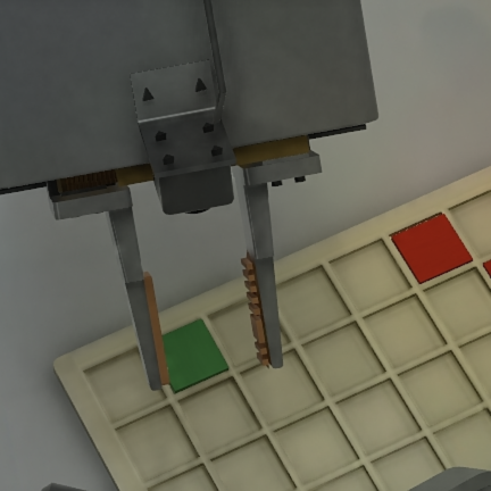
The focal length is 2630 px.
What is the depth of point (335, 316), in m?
1.081
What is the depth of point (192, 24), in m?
0.881
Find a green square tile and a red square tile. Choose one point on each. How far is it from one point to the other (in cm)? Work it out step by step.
Green square tile: pixel (193, 350), depth ≈ 107.2 cm
Red square tile: pixel (427, 251), depth ≈ 109.0 cm
Gap across the image ≈ 10.6 cm
Depth gap = 109.0 - 107.2 = 1.8 cm
Straight-line distance = sqrt(gap across the image^2 + depth gap^2) = sqrt(10.6^2 + 1.8^2) = 10.8 cm
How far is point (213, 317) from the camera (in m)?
1.083
